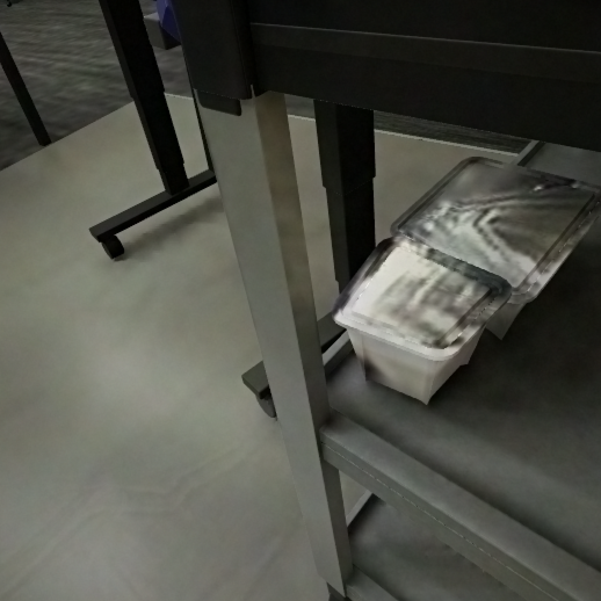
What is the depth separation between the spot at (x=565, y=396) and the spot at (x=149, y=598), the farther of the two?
38.2 centimeters
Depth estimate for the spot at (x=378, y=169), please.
171.7 centimeters
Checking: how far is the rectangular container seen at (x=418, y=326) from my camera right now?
40.9 centimeters
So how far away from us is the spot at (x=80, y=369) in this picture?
122.3 centimeters
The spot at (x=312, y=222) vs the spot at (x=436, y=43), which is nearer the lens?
the spot at (x=436, y=43)
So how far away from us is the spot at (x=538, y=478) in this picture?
40.9 centimeters
